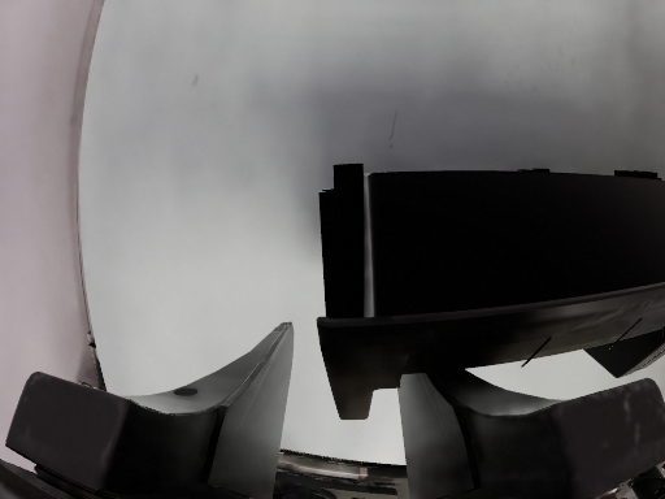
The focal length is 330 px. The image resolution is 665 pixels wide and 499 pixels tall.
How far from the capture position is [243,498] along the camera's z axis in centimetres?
7.3

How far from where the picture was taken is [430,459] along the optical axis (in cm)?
7.6

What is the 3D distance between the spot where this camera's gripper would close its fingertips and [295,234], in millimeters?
104

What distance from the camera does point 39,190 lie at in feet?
0.724

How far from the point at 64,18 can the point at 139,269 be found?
24.2cm

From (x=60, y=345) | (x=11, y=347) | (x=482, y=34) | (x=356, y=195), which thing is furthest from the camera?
(x=60, y=345)

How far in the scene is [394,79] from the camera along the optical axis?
0.193 metres

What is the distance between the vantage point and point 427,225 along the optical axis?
2.45 inches

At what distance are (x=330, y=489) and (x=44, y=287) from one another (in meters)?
0.368

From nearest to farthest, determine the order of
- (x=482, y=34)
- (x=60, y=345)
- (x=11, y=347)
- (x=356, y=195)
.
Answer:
(x=356, y=195) → (x=482, y=34) → (x=11, y=347) → (x=60, y=345)

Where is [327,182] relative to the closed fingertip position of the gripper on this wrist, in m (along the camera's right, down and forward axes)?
(-0.008, -0.073, 0.079)

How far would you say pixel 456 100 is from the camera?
0.194 meters

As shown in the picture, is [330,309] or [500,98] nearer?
[330,309]

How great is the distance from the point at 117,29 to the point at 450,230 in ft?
0.921

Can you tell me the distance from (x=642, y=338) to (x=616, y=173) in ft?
0.207

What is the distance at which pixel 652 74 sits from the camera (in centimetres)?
16.5

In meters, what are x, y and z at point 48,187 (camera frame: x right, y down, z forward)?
(-0.268, -0.058, 0.232)

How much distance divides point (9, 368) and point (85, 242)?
156 mm

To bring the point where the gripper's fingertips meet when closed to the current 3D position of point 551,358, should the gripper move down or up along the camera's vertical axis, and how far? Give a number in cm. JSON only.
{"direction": "down", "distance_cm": 7.4}

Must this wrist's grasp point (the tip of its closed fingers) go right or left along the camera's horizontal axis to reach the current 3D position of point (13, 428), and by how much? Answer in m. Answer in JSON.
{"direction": "left", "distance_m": 0.049}

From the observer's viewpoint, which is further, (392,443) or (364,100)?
(392,443)

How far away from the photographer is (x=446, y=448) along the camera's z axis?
0.065 metres

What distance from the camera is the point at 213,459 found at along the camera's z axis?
2.08 inches

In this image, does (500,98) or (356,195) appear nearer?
(356,195)

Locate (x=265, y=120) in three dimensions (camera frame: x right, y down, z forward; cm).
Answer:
(-4.4, -8.5, 20.5)

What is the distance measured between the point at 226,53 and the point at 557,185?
21.1 cm

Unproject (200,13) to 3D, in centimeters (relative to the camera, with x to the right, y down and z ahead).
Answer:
(-9.2, -16.5, 18.0)
